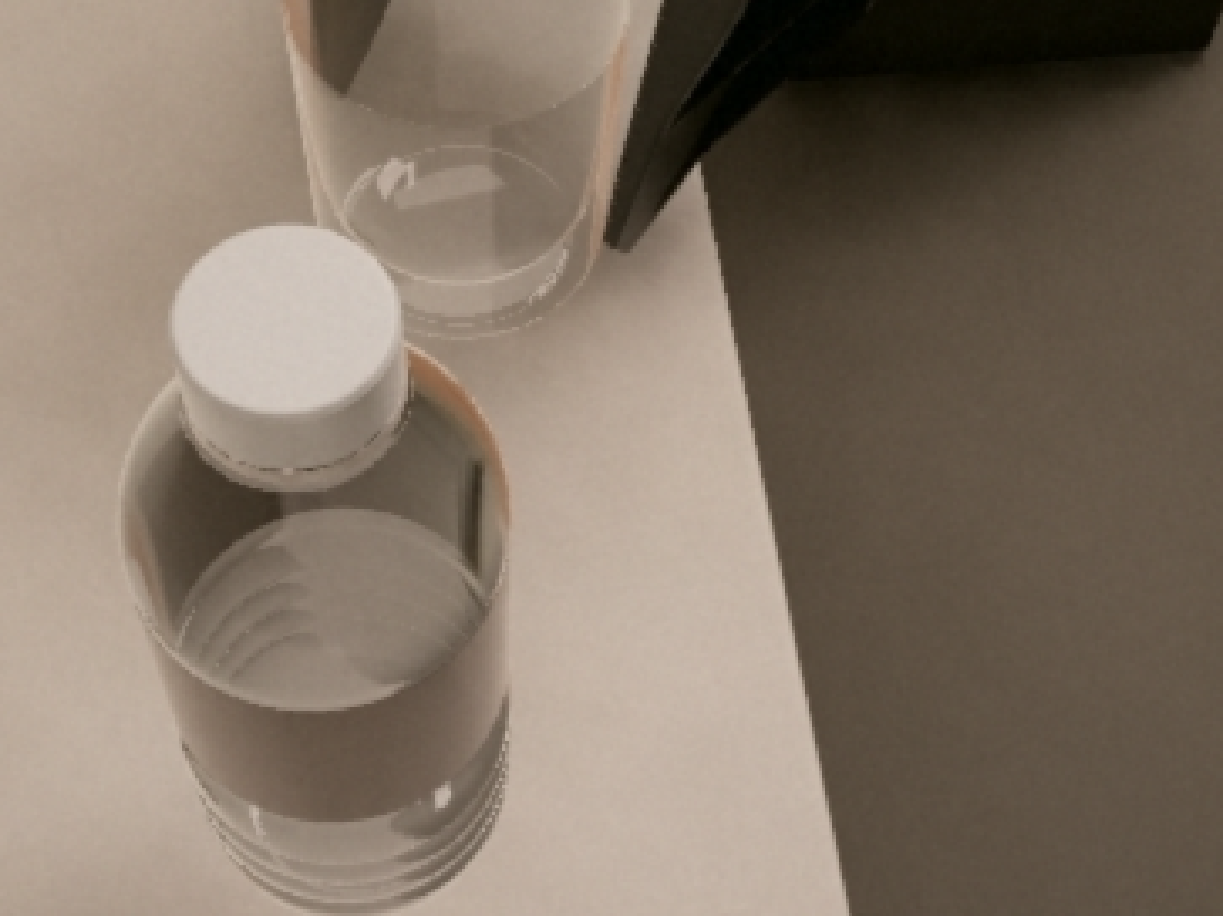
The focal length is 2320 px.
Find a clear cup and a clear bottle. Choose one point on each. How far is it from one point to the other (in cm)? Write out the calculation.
Clear cup: pixel (493, 69), depth ≈ 51.6 cm
Clear bottle: pixel (294, 587), depth ≈ 31.2 cm
Difference across the image ≈ 10.1 cm
Depth difference = 51.6 - 31.2 = 20.4 cm
Distance = sqrt(difference across the image^2 + depth difference^2) = sqrt(10.1^2 + 20.4^2) = 22.8 cm
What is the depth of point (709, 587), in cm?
47.4
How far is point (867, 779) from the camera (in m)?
0.598
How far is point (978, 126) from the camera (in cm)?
71.9
